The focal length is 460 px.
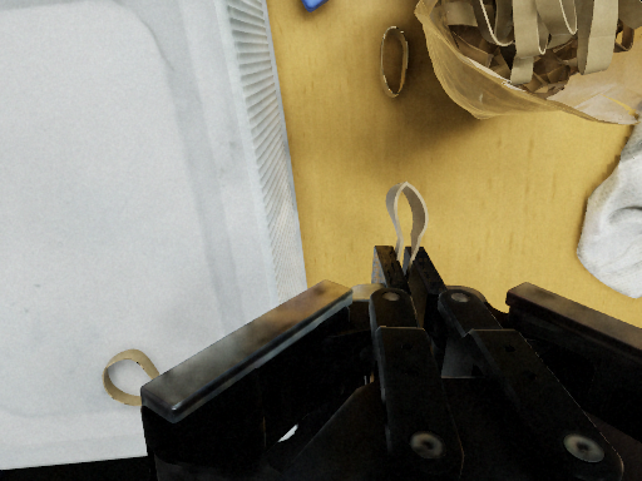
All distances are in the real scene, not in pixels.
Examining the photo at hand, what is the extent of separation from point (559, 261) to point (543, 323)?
41.0 cm

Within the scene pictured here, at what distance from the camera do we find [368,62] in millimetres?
412

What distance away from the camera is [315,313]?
0.372 ft

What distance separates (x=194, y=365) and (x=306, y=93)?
364 mm

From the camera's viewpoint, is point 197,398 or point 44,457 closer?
point 197,398

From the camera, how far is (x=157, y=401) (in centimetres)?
8.4

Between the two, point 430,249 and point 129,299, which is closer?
point 129,299

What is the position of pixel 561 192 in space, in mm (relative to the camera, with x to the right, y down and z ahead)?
(237, -48, 456)

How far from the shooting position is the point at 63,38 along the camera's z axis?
10.30 inches

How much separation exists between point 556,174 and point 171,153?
1.184 ft

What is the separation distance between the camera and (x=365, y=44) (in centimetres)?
40.7

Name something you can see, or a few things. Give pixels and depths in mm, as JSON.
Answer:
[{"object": "tan rubber bands", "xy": [127, 398], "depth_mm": 340}, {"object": "rubber band", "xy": [403, 40], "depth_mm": 399}]

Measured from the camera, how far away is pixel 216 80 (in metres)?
0.265

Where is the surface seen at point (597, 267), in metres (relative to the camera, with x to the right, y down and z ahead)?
(0.287, 0.028, 0.481)

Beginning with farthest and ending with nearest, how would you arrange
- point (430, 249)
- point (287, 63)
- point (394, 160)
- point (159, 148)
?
1. point (430, 249)
2. point (394, 160)
3. point (287, 63)
4. point (159, 148)

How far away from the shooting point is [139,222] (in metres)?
0.299

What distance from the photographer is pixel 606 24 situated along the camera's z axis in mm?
236

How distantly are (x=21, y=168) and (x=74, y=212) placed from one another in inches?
1.55
